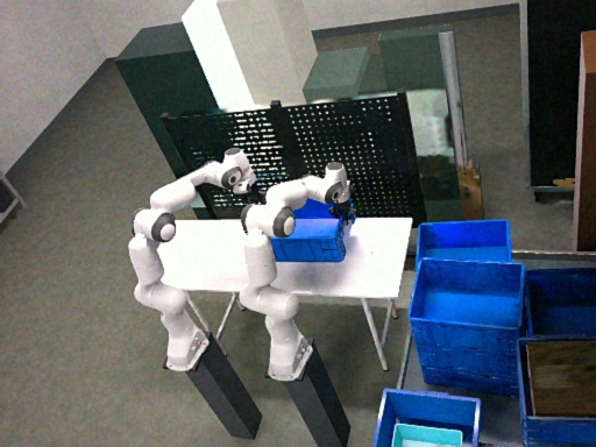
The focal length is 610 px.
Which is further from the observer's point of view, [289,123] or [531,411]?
[289,123]

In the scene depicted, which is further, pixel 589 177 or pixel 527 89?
pixel 527 89

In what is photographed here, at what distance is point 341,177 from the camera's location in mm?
2542

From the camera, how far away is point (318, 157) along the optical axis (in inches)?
128.07

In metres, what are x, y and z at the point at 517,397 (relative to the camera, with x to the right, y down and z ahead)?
(0.902, 0.715, 2.489)

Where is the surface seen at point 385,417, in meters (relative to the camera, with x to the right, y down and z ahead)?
(0.328, 0.724, 2.262)

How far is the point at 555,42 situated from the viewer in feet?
10.027

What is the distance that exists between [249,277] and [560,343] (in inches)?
43.97

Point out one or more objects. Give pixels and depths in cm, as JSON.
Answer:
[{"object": "crate", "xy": [495, 289], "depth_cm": 251.7}]

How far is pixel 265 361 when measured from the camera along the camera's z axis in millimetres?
3577

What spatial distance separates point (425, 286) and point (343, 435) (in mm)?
945

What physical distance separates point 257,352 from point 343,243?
1.199 m

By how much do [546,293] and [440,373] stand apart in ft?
1.780

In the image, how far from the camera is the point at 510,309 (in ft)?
7.988

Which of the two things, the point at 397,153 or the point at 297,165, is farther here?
the point at 297,165

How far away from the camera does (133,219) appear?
2438 mm

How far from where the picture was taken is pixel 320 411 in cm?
277.7

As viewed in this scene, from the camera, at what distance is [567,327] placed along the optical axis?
2.309 meters
